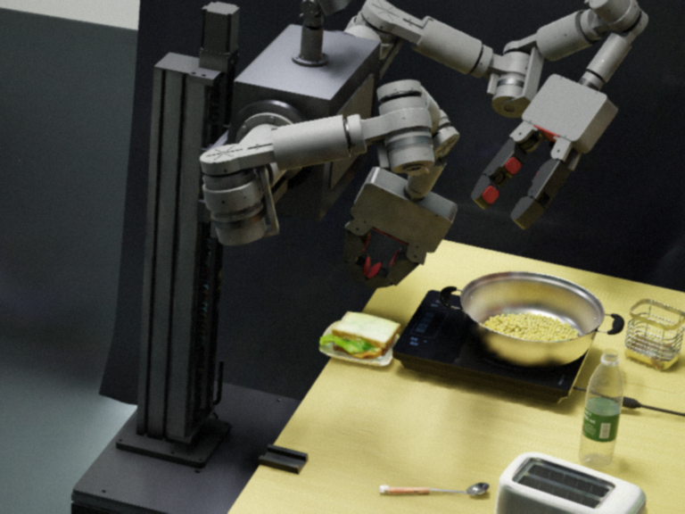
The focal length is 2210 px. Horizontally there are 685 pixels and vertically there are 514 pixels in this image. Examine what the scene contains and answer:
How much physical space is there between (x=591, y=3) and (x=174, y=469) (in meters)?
1.231

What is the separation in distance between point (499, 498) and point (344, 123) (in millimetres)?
671

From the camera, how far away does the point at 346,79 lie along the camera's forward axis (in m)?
3.968

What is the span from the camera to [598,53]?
4.316m

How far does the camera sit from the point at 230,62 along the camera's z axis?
4070mm

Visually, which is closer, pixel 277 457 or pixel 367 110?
pixel 277 457

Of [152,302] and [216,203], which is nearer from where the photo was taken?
[216,203]

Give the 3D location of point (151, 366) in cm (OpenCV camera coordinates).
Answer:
(-37.9, 21.6, 437.2)

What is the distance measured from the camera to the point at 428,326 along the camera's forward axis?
13.834 feet

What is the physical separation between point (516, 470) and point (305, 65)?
0.892 meters

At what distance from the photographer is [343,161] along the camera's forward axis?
4.051 metres

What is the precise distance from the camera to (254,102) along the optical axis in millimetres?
3925

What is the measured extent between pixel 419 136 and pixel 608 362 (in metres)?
0.535

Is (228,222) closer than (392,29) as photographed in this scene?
Yes

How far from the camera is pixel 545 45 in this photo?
14.476 ft

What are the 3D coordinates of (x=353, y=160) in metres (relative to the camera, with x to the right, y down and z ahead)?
(0.021, -0.181, 4.122)

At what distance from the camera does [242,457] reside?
14.557ft
